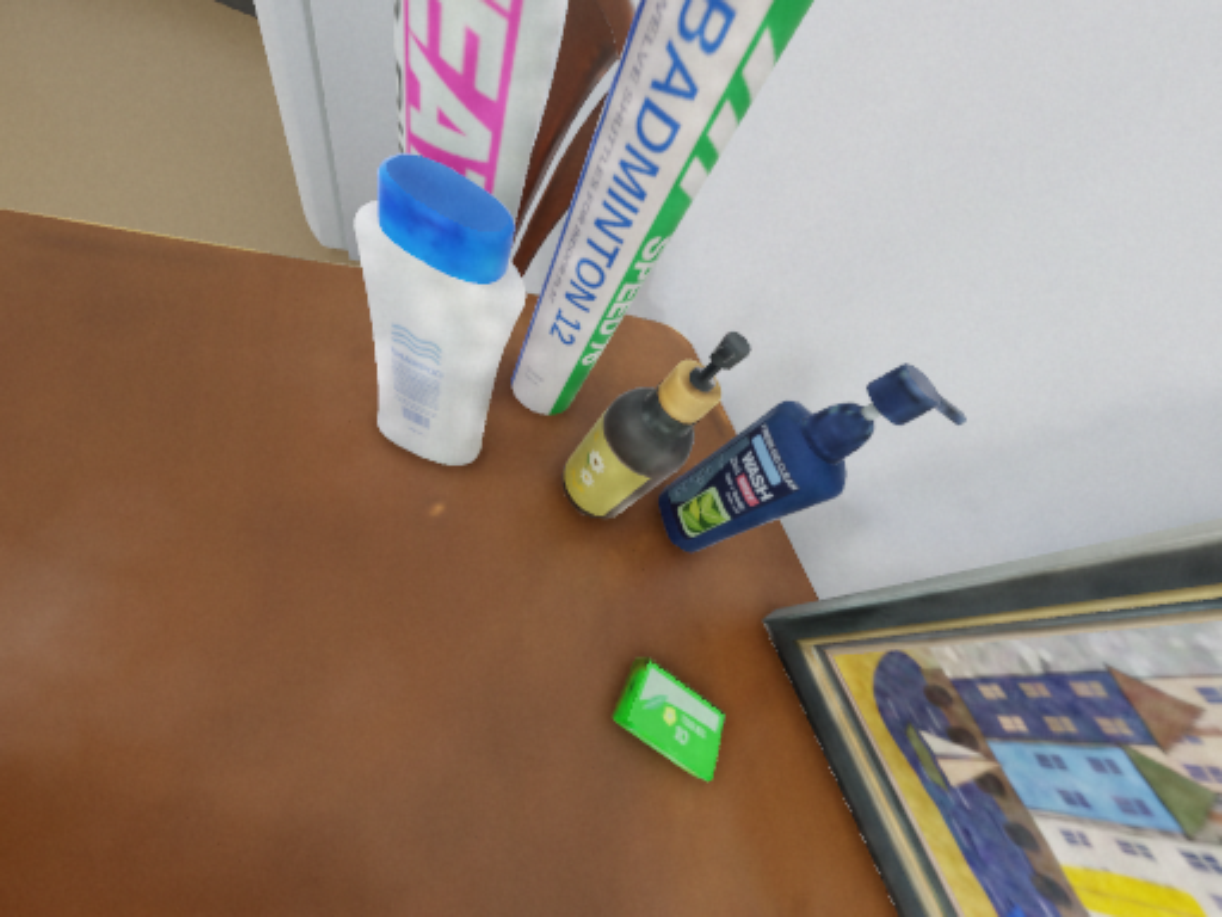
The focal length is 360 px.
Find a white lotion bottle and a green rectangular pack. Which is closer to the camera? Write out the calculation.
White lotion bottle: pixel (430, 218), depth: about 14.5 cm
Green rectangular pack: pixel (688, 722), depth: about 27.8 cm
Comparison: 14.5 < 27.8
Closer to the camera: white lotion bottle
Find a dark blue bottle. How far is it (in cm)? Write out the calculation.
Pixel: (724, 500)
Opposite edges: (721, 448), (771, 520)
Size in pixels = sqrt((771 - 721)^2 + (520 - 448)^2) = 88 px
True size: about 7.0 cm
Depth = focal length * true size / size in pixels = 360 * 7.0 / 88 = 28.6 cm
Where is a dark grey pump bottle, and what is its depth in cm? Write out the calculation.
Pixel: (633, 452)
Opposite edges: (596, 422), (658, 484)
Size in pixels = sqrt((658 - 596)^2 + (484 - 422)^2) = 88 px
True size: about 6.7 cm
Depth = focal length * true size / size in pixels = 360 * 6.7 / 88 = 27.4 cm
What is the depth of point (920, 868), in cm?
29.1
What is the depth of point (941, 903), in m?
0.286
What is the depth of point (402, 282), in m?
0.172
